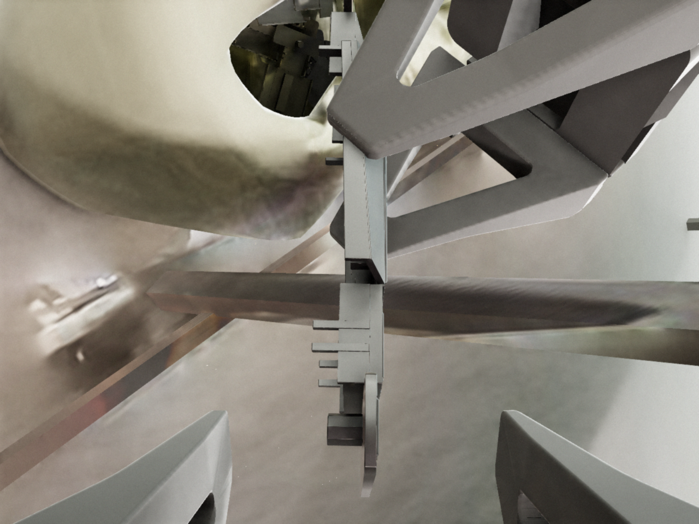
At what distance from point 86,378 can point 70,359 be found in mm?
31

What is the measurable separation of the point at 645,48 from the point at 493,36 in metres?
0.067

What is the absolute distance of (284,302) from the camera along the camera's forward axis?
618 mm

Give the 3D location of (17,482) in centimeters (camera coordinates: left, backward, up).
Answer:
(36.9, -71.2, -24.5)

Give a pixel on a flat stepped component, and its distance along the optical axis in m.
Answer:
[353,379], 0.119 m

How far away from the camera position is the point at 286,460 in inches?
39.79

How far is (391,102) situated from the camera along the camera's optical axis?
0.417 feet

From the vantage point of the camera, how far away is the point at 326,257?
1.077 meters

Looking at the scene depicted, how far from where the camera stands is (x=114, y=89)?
437mm

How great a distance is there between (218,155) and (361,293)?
0.339 metres

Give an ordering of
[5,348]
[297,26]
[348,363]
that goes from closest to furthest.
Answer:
[348,363]
[297,26]
[5,348]

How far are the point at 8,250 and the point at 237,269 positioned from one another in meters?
0.315

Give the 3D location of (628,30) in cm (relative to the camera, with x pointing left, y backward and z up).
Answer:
(-5.3, -12.2, 4.4)

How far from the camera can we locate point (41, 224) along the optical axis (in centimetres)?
73.1

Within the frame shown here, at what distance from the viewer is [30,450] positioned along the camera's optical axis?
581mm

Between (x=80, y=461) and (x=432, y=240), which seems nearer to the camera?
(x=432, y=240)

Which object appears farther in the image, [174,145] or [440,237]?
[174,145]

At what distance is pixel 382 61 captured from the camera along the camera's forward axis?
0.130 meters
